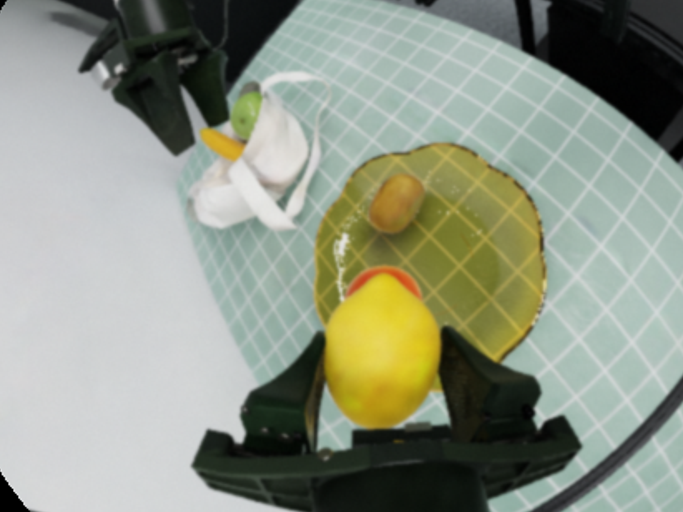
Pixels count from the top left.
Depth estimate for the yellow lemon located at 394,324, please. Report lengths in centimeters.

around 12.7 cm

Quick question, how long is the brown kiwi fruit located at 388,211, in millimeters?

around 64 mm

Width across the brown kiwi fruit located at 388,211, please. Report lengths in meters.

around 0.046 m

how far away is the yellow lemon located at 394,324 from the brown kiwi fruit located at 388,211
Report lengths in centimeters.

around 16.8 cm

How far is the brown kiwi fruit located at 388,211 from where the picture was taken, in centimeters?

around 28.1 cm

